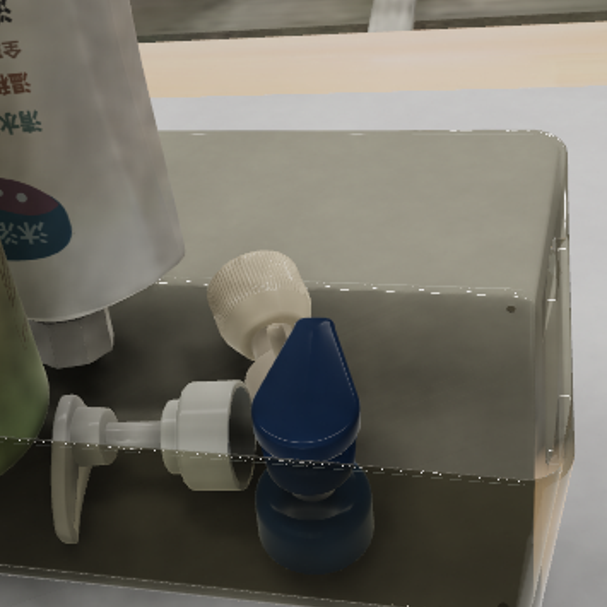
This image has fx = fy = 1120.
Query: Is the surface at (483, 111) more distant from the camera than 8 in? (yes/no)
Result: yes
Query: Which of these is closer to the viewer: the surface at (282, 337) or the surface at (604, 375)?
Result: the surface at (282, 337)
Query: Quick one: depth of the surface at (123, 296)?
Result: approximately 15.1 in
Query: What's the camera depth reading for the surface at (53, 267)?
Result: approximately 14.9 in
Query: Say the depth of the surface at (556, 570).
Result: approximately 13.8 in
Query: the camera and the surface at (580, 524) less than 9 in apart? (yes/no)
Result: no
Query: Calculate the distance from the surface at (556, 570) to the surface at (53, 267).
Result: approximately 7.5 in
